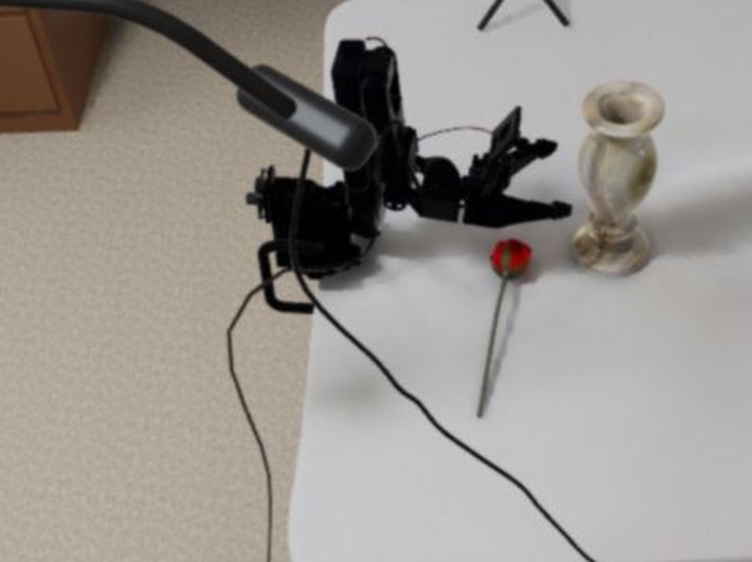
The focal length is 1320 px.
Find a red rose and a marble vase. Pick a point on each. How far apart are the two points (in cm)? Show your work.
Red rose: pixel (516, 263), depth ≈ 132.8 cm
Marble vase: pixel (621, 153), depth ≈ 122.4 cm
Difference in the image plane ≈ 12.7 cm
Depth difference = 132.8 − 122.4 = 10.4 cm
Distance = √(difference in the image plane² + depth difference²) = √(12.7² + 10.4²) = 16.4 cm
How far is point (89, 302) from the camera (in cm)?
246.7
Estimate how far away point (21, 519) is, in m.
2.177
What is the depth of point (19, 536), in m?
2.155
